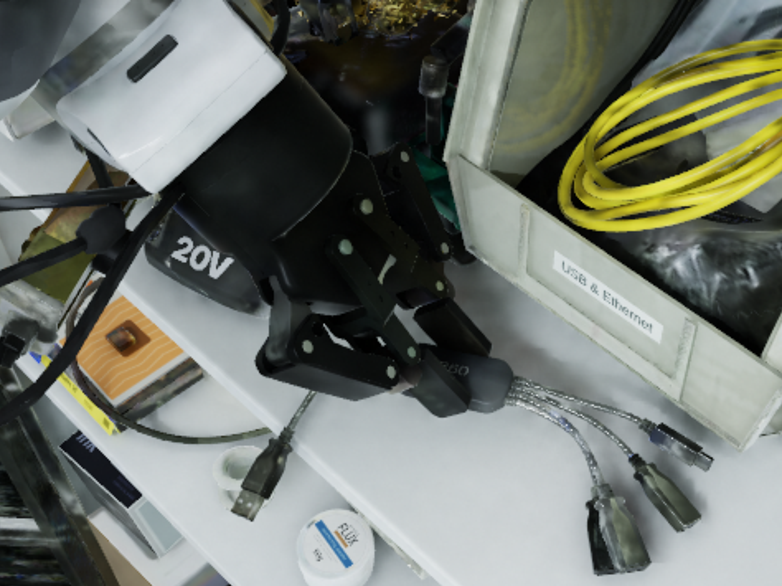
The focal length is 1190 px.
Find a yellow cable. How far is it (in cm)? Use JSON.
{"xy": [774, 154], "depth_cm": 48.7}
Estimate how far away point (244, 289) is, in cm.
61.6
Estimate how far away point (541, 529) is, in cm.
54.5
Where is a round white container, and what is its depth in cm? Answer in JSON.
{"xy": [337, 573], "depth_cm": 85.4}
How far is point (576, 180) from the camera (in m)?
0.573
